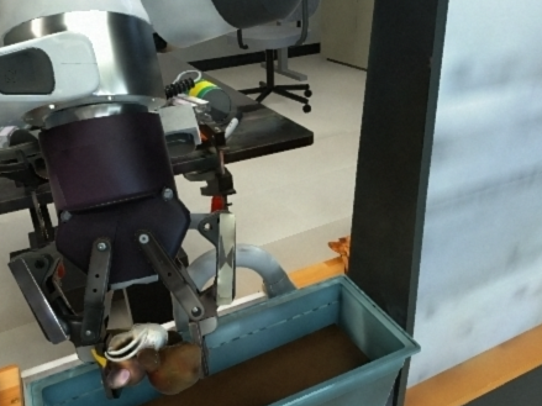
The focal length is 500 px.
Of the two, the grey faucet spout located at [269, 264] and the point at [521, 327], which is closest to the camera?
The grey faucet spout located at [269, 264], it seems.

Of the two, the point at [324, 309] and the point at [167, 362], which is closest to the camera?
The point at [167, 362], it seems.

Of the two, the point at [419, 57] and the point at [110, 24], which is closest to the camera?
The point at [110, 24], it seems.

Estimate how far from the lens the point at [133, 354] is. Give it in meters.
It's about 0.303m away.

So is the point at [132, 53] further from the camera than 0.7m, would you say?
nope

